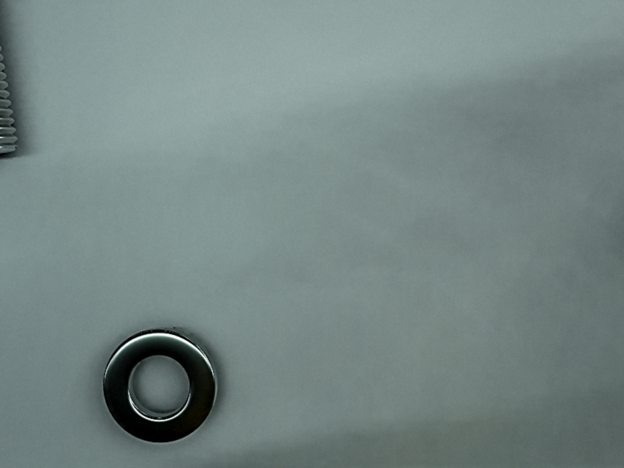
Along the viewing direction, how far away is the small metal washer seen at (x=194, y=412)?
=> 8.5 cm
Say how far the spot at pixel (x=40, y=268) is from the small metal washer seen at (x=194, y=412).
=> 3.7 cm
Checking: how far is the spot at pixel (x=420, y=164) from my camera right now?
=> 8.7 cm
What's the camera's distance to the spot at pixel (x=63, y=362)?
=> 8.9 cm
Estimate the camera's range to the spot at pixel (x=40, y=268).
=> 8.8 cm
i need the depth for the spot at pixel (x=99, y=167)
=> 8.7 cm
